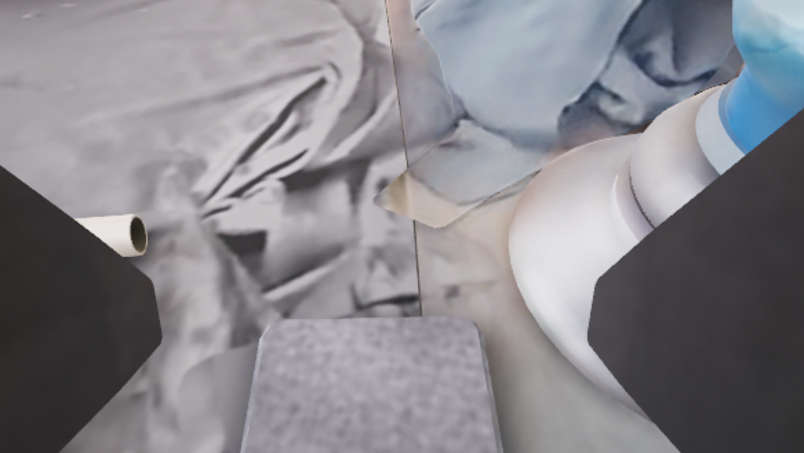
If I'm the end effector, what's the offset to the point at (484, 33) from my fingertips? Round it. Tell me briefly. 4 cm right, 6 cm up and 16 cm forward, gripper frame.
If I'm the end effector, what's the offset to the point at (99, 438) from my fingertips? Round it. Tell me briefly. 7 cm left, 4 cm down and 2 cm forward, gripper frame.
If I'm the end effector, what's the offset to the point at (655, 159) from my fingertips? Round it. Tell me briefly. 8 cm right, 2 cm up and 6 cm forward, gripper frame.
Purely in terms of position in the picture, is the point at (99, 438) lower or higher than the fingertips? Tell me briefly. The point at (99, 438) is lower in the picture.
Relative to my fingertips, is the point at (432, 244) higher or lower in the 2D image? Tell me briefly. In the 2D image, the point at (432, 244) appears higher than the fingertips.
